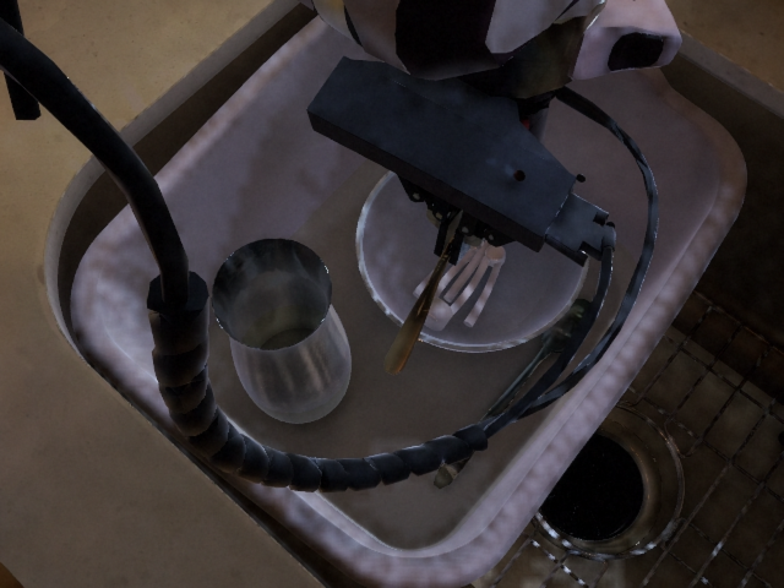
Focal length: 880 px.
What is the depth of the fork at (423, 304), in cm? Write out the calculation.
Real size ≈ 9.2 cm
Edge pixels: (389, 373), (449, 253)
Size in pixels = sqrt((449 - 389)^2 + (373 - 253)^2) = 134 px
Depth = focal length * real size / size in pixels = 880 * 9.2 / 134 = 60.4 cm
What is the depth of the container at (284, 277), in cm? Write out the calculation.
Real size ≈ 7.2 cm
Edge pixels: (230, 342), (333, 308)
Size in pixels = sqrt((333 - 230)^2 + (342 - 308)^2) = 108 px
Depth = focal length * real size / size in pixels = 880 * 7.2 / 108 = 58.7 cm
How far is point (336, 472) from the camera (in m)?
0.296
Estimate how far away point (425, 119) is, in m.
0.426
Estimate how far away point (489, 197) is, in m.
0.410
